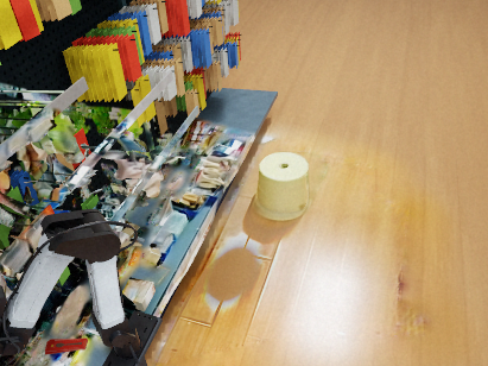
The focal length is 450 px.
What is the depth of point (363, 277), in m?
1.92
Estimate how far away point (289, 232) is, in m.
2.18
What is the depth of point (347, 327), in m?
1.74
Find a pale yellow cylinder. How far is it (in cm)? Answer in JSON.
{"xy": [283, 196], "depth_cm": 223.2}
